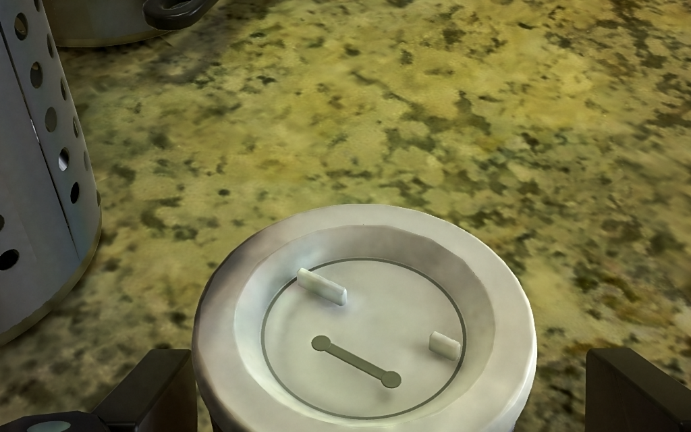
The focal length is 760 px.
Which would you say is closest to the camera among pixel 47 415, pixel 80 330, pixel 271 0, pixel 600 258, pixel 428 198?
pixel 47 415

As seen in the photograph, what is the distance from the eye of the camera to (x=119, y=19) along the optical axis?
1.204 ft

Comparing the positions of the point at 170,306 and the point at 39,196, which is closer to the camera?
the point at 39,196

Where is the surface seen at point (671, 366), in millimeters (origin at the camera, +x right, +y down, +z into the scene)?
(100, 46, 235)

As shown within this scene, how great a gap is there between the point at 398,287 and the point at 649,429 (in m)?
0.039

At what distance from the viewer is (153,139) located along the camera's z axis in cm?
32.1

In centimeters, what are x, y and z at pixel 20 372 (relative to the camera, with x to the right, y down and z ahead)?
(-9.9, 4.8, 23.4)

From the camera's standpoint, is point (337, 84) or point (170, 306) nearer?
point (170, 306)

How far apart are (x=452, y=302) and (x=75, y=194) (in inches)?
7.40

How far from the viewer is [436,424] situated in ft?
0.306

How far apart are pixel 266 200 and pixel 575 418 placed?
5.36 inches

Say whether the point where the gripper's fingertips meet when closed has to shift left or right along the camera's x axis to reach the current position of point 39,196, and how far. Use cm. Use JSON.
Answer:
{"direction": "left", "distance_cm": 9.9}

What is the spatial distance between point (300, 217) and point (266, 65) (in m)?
0.256

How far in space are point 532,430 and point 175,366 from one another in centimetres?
13.6

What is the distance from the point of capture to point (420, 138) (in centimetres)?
32.1

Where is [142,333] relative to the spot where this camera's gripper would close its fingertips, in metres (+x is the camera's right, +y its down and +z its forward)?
(-0.072, 0.006, 0.110)

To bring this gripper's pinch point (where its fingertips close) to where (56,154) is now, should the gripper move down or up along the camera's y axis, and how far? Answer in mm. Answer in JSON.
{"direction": "up", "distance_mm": 50}

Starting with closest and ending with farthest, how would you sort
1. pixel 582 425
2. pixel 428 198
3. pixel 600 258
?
pixel 582 425
pixel 600 258
pixel 428 198

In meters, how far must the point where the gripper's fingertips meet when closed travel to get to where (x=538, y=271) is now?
0.143

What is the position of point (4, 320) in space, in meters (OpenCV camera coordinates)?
(-0.104, 0.032, 0.233)

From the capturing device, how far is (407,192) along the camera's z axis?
296 millimetres

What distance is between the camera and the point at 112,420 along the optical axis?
91 millimetres

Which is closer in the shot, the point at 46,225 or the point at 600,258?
the point at 46,225

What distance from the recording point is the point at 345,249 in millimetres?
120

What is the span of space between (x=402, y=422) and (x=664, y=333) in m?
0.178

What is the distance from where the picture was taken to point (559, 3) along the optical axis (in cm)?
41.1

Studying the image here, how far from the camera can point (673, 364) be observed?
0.235 m
